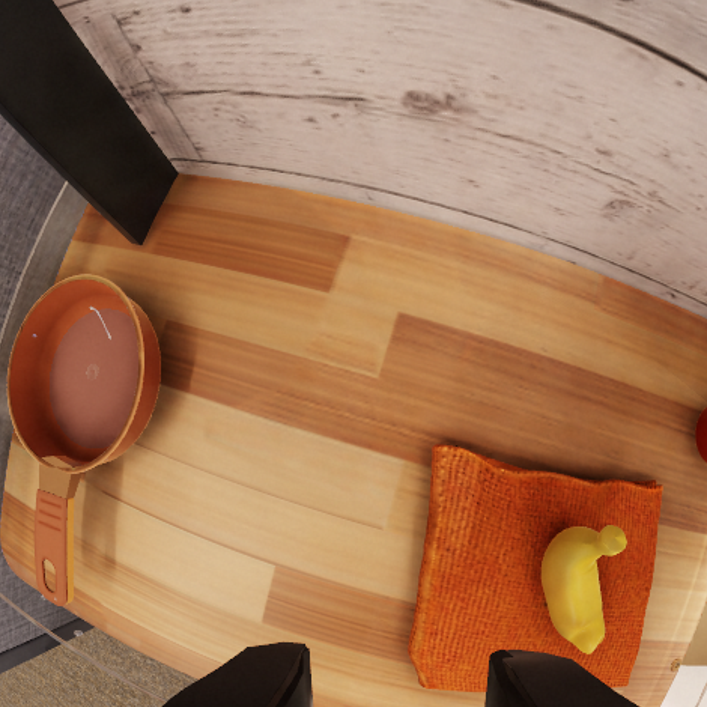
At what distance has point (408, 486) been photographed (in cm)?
16.7

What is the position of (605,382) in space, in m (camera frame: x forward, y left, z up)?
(0.168, -0.112, -0.011)

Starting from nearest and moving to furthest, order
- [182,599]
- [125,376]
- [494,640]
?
[494,640], [182,599], [125,376]

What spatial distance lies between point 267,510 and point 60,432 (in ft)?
0.390

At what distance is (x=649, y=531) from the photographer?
0.467ft

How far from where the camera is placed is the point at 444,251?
0.608ft

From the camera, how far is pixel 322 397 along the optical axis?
17.7cm

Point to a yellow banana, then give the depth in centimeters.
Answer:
(572, 620), 12.3 centimeters

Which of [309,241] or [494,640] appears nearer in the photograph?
[494,640]

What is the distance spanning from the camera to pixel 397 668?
5.94 inches

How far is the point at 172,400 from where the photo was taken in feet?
0.600

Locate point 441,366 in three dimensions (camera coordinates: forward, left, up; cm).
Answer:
(17.6, -3.7, -0.5)

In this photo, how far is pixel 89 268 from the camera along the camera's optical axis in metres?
0.202

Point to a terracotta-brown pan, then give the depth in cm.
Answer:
(66,355), 19.1 cm

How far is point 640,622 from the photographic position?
0.431 feet

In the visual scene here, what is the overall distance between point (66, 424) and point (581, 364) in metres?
0.250

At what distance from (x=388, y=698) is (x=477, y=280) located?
0.638 feet

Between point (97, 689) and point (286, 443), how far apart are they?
1.006 metres

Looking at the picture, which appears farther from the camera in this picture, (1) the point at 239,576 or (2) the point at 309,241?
(2) the point at 309,241
